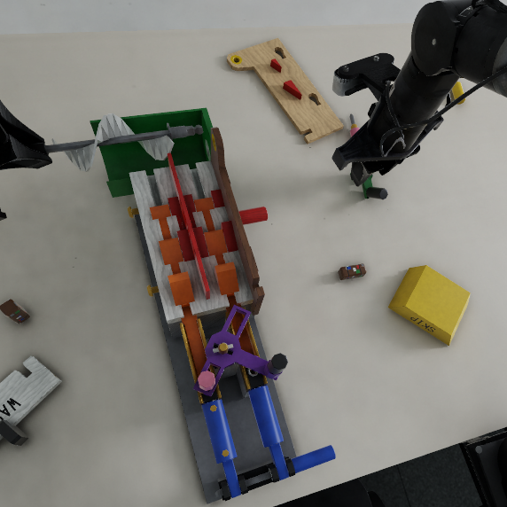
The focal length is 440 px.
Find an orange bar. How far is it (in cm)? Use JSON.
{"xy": [223, 277], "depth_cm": 45.8}
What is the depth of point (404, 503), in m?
1.26
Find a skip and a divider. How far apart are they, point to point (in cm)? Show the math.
Skip: pixel (411, 301), depth ≈ 57.7 cm
Divider: pixel (195, 241), depth ≈ 45.1 cm
Difference in the image plane ≈ 26.0 cm
Depth difference = 57.7 - 45.1 = 12.6 cm
Total distance = sqrt(difference in the image plane^2 + depth difference^2) = sqrt(26.0^2 + 12.6^2) = 28.9 cm
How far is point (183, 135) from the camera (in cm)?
48.9
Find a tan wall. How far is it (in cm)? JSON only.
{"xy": [283, 89], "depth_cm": 66.9}
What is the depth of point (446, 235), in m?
0.66
